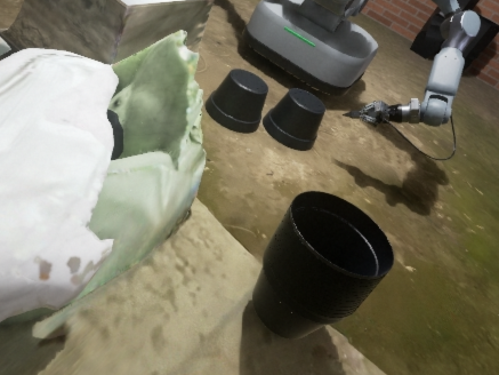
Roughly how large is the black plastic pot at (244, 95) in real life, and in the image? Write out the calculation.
True span ≈ 22.9 cm
Edge pixels: (227, 129), (246, 71)
Span in the image = √((246 - 227)² + (129 - 71)²) = 61 px
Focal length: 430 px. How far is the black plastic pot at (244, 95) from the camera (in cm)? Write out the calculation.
Distance = focal length × true span / span in the image = 430 × 22.9 / 61 = 161.4 cm
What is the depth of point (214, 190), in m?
1.26
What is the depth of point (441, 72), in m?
1.50
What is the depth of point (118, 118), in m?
1.04
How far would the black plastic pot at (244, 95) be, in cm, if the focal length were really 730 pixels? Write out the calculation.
Distance = focal length × true span / span in the image = 730 × 22.9 / 61 = 274.0 cm
